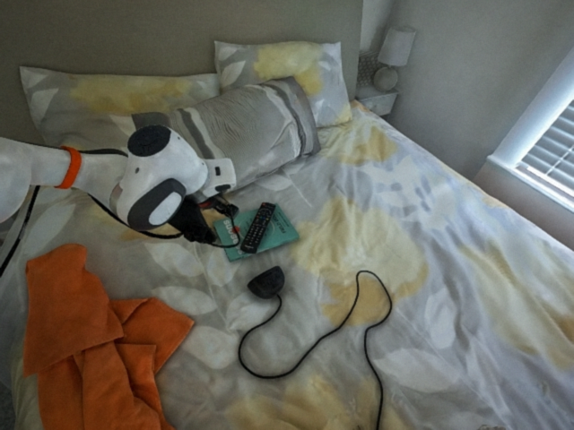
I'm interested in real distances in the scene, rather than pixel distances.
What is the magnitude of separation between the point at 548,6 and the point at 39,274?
196.0 centimetres

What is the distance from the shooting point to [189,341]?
0.650 m

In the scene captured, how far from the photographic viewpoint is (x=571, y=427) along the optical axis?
2.023 feet

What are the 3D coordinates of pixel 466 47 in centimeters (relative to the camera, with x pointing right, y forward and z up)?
(90.4, 141.3, 84.0)

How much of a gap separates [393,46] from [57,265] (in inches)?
70.78

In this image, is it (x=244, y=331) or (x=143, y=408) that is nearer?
(x=143, y=408)

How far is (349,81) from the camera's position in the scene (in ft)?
5.038

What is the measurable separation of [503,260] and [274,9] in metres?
1.308

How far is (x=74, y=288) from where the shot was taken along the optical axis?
2.125 ft

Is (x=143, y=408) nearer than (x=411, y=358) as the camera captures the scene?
Yes

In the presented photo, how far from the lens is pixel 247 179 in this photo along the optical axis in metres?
1.007

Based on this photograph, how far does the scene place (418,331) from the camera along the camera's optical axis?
0.739m

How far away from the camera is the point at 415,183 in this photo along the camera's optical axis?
3.761 ft

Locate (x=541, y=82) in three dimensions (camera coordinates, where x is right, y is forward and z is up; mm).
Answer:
(1101, 1218, 573)

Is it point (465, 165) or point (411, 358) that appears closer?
point (411, 358)

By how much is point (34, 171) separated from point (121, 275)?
1.365ft

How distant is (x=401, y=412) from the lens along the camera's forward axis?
606mm
